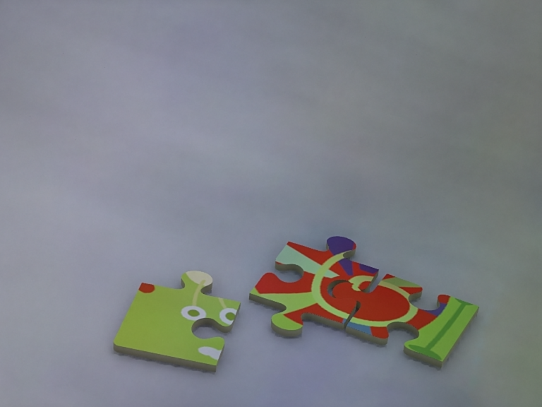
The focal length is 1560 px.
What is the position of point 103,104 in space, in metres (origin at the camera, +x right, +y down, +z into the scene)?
(-0.057, -0.033, 0.529)

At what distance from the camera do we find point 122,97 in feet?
1.750

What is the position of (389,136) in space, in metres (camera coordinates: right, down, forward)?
(0.040, -0.023, 0.527)

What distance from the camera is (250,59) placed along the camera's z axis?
1.850ft

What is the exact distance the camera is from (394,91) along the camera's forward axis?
1.814 ft

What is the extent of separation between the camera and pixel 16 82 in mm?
536

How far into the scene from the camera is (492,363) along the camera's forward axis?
0.431 metres

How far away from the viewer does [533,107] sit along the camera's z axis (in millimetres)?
552

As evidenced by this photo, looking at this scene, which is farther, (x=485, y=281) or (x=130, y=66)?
(x=130, y=66)

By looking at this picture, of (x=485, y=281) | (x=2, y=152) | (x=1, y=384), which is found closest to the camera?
(x=1, y=384)

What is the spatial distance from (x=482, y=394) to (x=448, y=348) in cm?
1.7

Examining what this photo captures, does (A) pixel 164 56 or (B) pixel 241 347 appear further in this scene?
(A) pixel 164 56

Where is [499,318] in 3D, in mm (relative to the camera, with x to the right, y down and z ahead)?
(66, 33, 448)

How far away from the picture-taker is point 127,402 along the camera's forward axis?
405mm

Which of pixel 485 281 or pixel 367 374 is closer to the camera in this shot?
pixel 367 374

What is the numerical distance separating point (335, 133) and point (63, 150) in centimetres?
9.2

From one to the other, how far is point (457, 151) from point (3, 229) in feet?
0.512

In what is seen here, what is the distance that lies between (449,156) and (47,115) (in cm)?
13.4

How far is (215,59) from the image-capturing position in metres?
0.561

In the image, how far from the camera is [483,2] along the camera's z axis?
61.9cm

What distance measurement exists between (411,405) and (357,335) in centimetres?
3.0

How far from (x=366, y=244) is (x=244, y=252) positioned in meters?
0.038

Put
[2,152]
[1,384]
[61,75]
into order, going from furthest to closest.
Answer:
[61,75] > [2,152] > [1,384]
